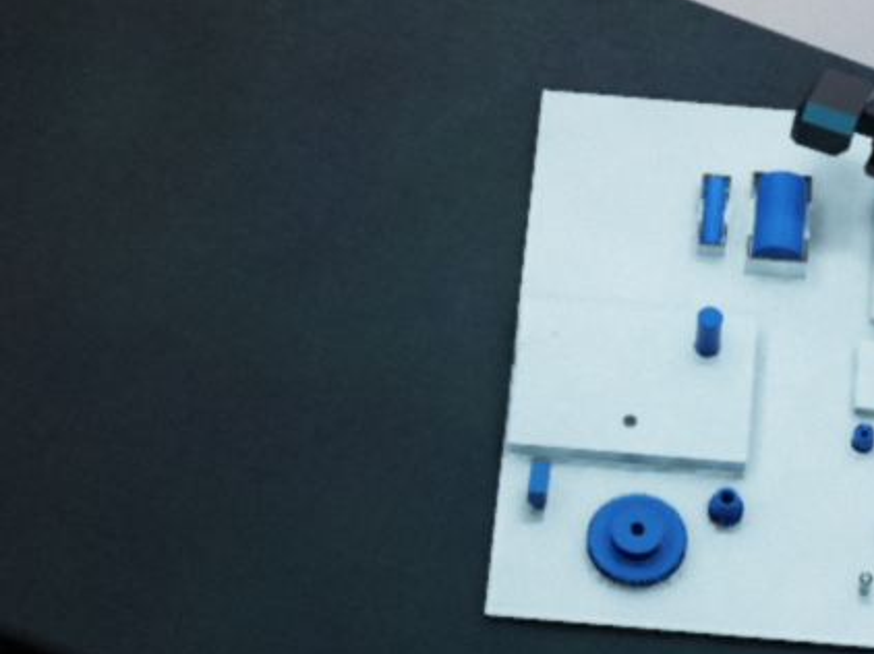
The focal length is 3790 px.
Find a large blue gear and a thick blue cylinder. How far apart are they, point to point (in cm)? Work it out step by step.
Large blue gear: pixel (628, 526), depth: about 232.4 cm
Thick blue cylinder: pixel (771, 236), depth: about 241.7 cm
Offset across the image: about 20.2 cm
Depth offset = 241.7 - 232.4 = 9.3 cm
Straight-line distance = sqrt(offset across the image^2 + depth offset^2) = sqrt(20.2^2 + 9.3^2) = 22.2 cm
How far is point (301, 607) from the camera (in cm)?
231.9
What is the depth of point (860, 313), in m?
2.428
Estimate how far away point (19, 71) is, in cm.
250.5
